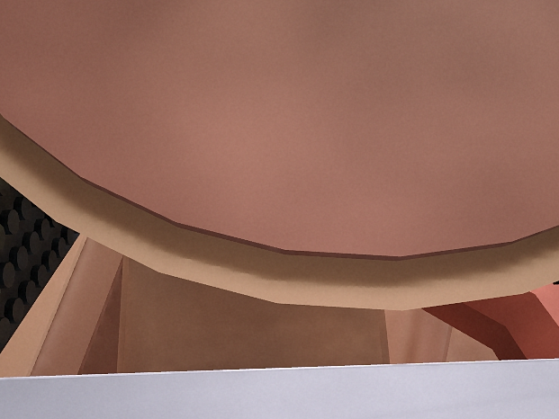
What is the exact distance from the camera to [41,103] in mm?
47

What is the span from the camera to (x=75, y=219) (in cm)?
4.5

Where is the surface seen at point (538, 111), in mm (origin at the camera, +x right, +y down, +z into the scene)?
(22, -8, 47)

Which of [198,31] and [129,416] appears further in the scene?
[198,31]

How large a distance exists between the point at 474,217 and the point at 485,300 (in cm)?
7.2

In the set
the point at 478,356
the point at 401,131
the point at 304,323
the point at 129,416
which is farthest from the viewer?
the point at 478,356

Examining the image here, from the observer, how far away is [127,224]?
4.5 cm

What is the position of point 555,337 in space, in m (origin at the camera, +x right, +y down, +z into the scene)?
(0.051, 0.024, 0.100)

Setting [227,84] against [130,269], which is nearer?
[227,84]

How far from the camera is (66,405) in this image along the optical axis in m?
0.03

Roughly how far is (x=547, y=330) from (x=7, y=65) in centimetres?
9.8

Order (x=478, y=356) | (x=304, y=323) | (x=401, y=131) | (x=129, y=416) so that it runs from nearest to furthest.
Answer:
(x=129, y=416), (x=401, y=131), (x=304, y=323), (x=478, y=356)

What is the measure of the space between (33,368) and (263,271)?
0.618ft

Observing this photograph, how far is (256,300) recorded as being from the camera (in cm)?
9.9

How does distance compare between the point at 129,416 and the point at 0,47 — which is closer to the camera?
the point at 129,416

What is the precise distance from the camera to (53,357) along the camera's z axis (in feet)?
0.66

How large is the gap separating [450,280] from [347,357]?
5.6cm

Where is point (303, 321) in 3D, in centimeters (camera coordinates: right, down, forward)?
(0.4, 2.0, 9.7)

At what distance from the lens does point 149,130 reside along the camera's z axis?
0.05 meters

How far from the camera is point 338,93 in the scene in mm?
47

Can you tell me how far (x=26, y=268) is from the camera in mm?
73
